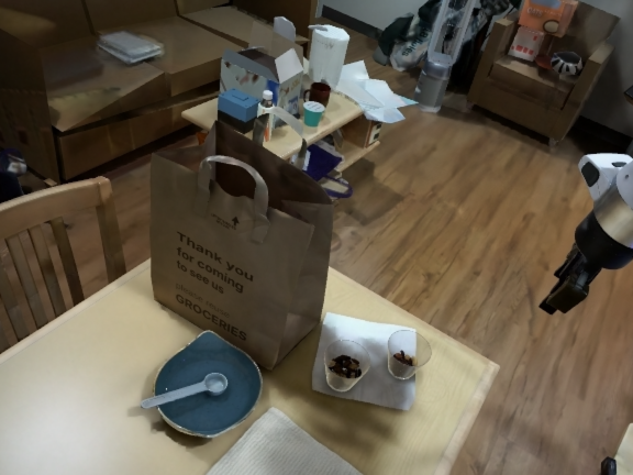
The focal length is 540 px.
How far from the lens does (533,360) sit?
2193 mm

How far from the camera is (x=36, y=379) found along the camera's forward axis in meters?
0.96

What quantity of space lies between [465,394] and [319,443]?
32.7 centimetres

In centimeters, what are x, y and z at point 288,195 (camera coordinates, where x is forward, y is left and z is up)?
(98.4, 5.0, 7.7)

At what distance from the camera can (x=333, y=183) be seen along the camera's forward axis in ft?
8.47

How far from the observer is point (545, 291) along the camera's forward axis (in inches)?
99.76

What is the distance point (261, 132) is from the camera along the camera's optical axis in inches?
38.04

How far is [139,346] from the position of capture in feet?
3.41

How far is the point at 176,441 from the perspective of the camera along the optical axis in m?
0.91

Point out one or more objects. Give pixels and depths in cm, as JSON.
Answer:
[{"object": "clear plastic cup", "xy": [333, 349], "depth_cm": 103.8}, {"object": "measuring spoon", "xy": [215, 384], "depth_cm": 99.1}, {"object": "brown paper shopping bag", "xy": [237, 221], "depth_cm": 88.5}]

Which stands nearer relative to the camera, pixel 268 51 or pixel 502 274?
pixel 268 51

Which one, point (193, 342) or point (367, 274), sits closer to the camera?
point (193, 342)

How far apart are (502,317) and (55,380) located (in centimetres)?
189.5

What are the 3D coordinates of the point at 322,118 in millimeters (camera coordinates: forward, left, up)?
(2534, -30, 560)

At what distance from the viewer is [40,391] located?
37.18 inches

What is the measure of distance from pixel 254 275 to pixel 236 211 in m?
0.12

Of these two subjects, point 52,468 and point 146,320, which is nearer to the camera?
point 52,468

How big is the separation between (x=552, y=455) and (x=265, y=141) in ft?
5.38
